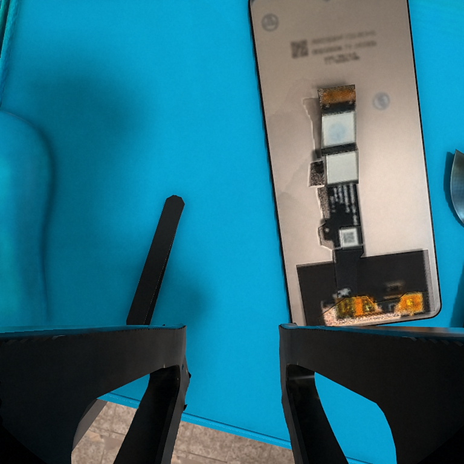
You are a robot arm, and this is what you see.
Query: For alignment with the black tweezers, how should the TCP move sideways and vertically in the tool frame? Reply in plain English.
Result: 3.8 cm to the left and 0.7 cm up.
Query: How should the jaws travel relative to themselves to get to the spot at pixel x=306, y=290? Reply in plain English.
Result: Travel 3.6 cm to the right, 0.1 cm up and 6.1 cm forward.
Query: How far is it from the fingertips to the spot at pixel x=313, y=72? Reply in plain English.
Result: About 12.7 cm from the spot at pixel x=313, y=72.
Query: To get the tool pointing straight at the spot at pixel x=110, y=130, which way do I go and by how much? Reply in plain English.
Result: Move 6.0 cm to the left and 7.8 cm up to align with the spot at pixel x=110, y=130.
